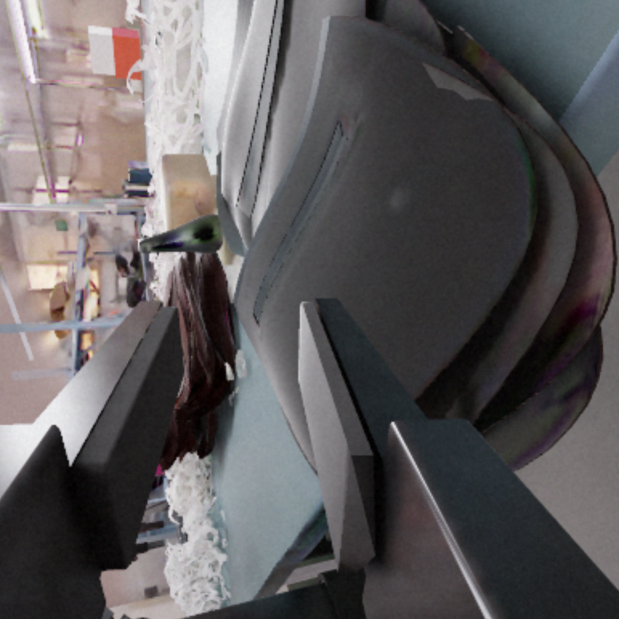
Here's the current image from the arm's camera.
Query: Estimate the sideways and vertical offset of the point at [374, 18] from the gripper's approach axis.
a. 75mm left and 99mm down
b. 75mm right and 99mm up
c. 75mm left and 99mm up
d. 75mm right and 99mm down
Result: b
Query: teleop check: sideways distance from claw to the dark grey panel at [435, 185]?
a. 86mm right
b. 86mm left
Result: a
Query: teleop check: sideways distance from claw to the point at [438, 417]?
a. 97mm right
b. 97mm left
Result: a
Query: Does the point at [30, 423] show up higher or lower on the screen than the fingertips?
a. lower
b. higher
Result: a
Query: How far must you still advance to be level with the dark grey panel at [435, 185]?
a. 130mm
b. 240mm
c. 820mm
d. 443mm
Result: a
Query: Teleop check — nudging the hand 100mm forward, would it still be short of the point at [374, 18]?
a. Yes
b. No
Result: a
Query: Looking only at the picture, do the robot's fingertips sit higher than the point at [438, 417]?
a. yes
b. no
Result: a
